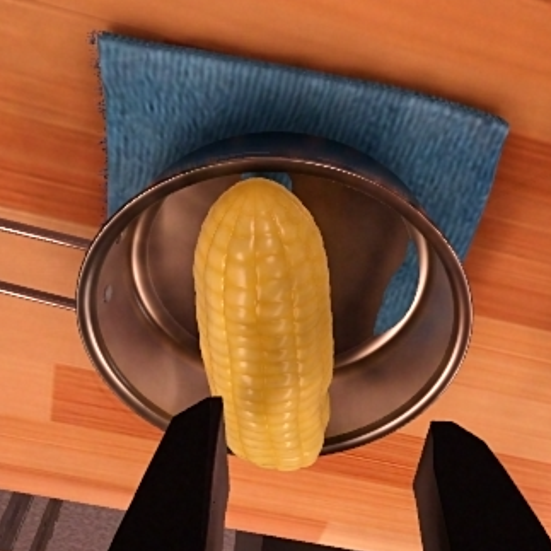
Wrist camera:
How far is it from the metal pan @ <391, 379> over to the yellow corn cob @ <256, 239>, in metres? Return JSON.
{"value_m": 0.080}
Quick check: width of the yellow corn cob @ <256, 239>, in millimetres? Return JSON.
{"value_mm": 31}
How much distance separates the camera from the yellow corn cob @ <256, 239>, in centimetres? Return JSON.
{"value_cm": 11.9}
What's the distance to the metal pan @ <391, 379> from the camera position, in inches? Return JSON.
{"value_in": 6.9}
